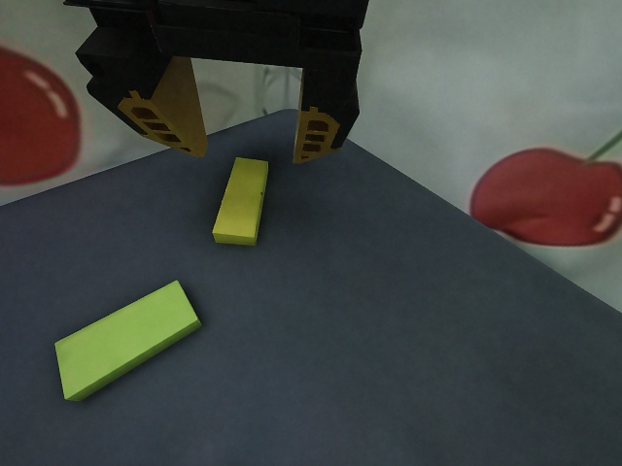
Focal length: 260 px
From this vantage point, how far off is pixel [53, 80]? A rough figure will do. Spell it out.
seventeen centimetres
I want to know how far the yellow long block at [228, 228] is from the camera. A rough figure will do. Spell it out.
eighteen centimetres
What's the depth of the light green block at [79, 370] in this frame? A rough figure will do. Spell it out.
twelve centimetres
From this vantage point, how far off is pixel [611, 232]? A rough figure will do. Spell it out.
twenty-one centimetres
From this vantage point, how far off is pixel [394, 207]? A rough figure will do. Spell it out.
twenty-four centimetres
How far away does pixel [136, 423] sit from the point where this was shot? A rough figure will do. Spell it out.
twelve centimetres
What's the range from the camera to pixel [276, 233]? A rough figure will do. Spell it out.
twenty centimetres
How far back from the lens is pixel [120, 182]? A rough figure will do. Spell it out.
twenty-one centimetres
